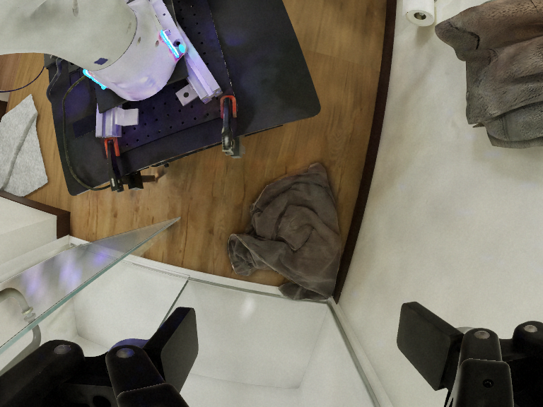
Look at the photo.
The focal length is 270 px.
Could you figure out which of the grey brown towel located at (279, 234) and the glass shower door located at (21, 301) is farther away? The grey brown towel.
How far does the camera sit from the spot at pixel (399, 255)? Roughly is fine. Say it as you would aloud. Eighty-one centimetres.
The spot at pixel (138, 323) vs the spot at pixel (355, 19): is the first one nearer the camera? No.
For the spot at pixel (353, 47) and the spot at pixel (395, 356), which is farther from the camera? The spot at pixel (353, 47).
